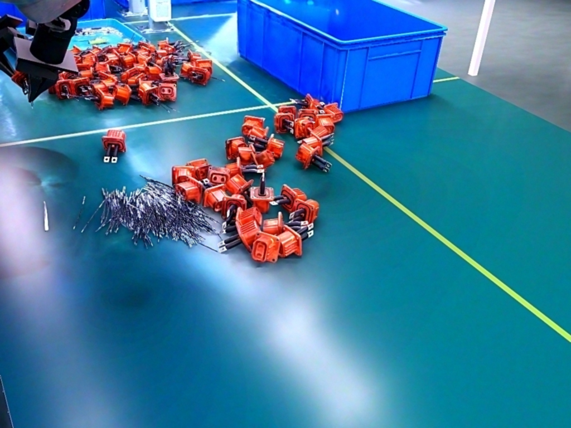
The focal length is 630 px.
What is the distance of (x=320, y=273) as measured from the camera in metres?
0.891

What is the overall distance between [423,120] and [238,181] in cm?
54.6

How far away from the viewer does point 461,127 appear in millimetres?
1369

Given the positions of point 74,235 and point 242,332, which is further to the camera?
point 74,235

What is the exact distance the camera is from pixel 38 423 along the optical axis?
64.4 centimetres

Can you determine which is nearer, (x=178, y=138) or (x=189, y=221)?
(x=189, y=221)

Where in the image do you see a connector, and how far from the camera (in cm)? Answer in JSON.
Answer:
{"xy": [265, 198], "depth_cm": 99.9}

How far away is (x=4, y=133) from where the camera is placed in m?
1.188

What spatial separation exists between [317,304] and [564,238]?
0.455 metres

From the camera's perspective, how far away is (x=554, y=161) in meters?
1.260

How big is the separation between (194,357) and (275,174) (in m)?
0.469

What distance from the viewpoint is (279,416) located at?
2.209 ft

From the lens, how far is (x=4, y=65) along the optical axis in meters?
1.215

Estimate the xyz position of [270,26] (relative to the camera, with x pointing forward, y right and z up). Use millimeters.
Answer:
(1495, -36, 446)

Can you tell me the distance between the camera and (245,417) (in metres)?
0.669

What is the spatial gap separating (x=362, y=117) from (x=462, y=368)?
0.742m

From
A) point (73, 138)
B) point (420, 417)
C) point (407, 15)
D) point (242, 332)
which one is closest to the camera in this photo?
point (420, 417)

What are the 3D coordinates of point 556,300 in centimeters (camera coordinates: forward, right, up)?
(87.9, 37.9, -12.1)
